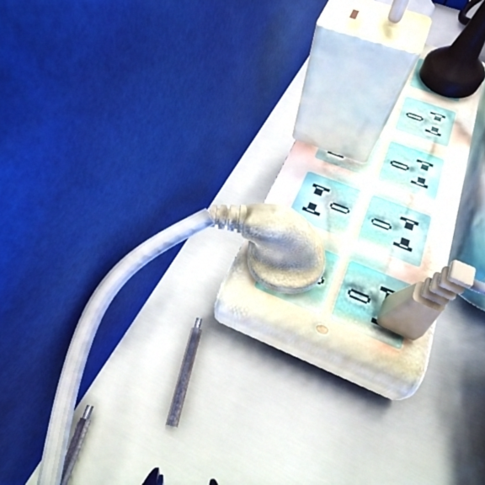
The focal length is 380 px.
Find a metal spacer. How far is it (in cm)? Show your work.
Location: (183, 376)
Opposite edges: (171, 425), (200, 318)
Apparent span = √((200 − 171)² + (425 − 318)²) = 111 px
True span ≈ 4.9 cm
Distance = focal length × true span ÷ apparent span = 380 × 4.9 ÷ 111 = 16.8 cm
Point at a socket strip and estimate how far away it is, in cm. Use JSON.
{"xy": [367, 202], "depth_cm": 19.3}
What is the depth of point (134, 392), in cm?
17.5
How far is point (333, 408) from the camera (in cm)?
17.6
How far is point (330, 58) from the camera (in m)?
0.162
